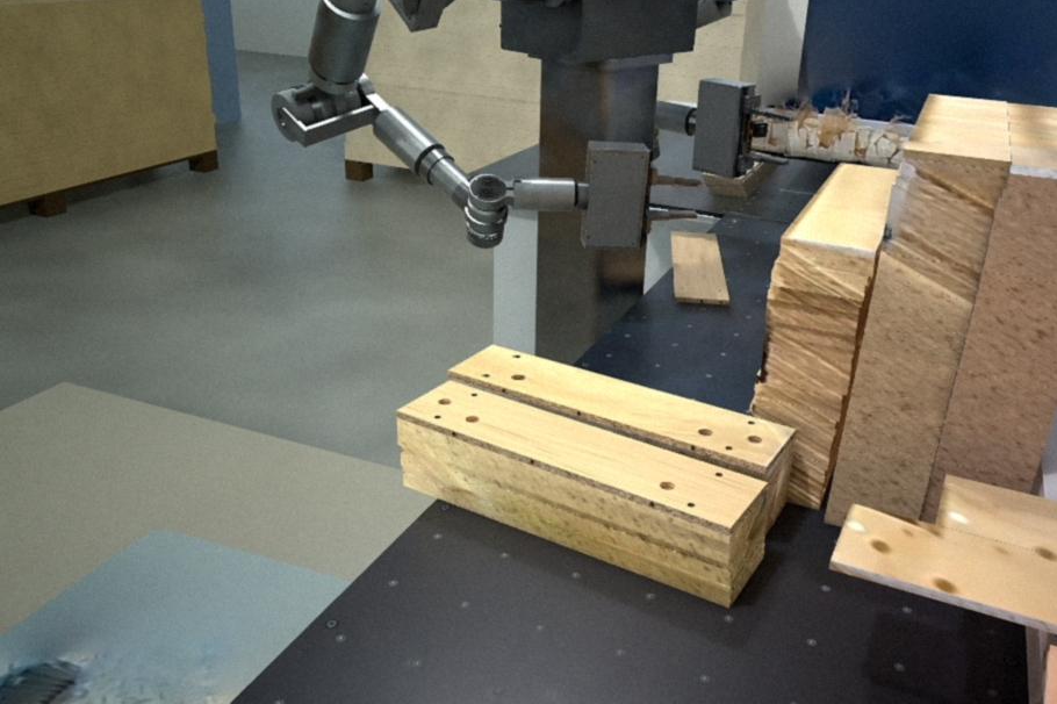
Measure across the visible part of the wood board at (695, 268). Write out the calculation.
Physical size: about 9.6 cm
Opposite edges: (672, 269), (722, 267)
Size in pixels = sqrt((722 - 672)^2 + (269 - 267)^2) = 50 px
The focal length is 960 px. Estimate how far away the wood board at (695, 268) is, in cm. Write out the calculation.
Depth = focal length * physical size / size in pixels = 960 * 9.6 / 50 = 184.3 cm
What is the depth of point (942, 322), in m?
0.916
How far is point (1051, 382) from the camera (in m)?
0.888
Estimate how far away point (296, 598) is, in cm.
203.7
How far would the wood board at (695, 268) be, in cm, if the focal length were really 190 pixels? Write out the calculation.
Depth = focal length * physical size / size in pixels = 190 * 9.6 / 50 = 36.5 cm
